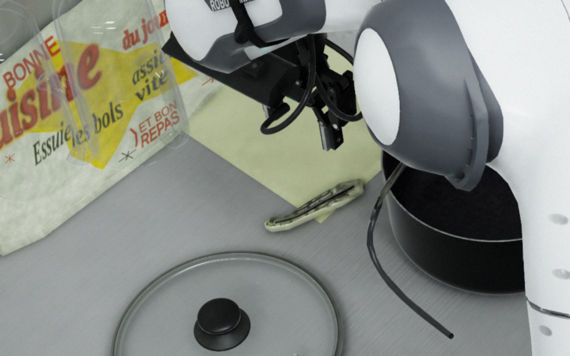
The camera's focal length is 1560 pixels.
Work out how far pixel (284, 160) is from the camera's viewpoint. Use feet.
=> 5.8 feet
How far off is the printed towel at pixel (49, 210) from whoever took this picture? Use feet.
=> 5.8 feet
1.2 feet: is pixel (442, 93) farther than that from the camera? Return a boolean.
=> True
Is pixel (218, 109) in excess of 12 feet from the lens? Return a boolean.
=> False
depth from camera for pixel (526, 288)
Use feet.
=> 2.8 feet
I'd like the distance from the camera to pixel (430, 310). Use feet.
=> 5.2 feet
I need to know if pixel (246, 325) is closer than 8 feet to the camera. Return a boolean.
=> True
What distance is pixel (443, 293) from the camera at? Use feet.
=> 5.3 feet
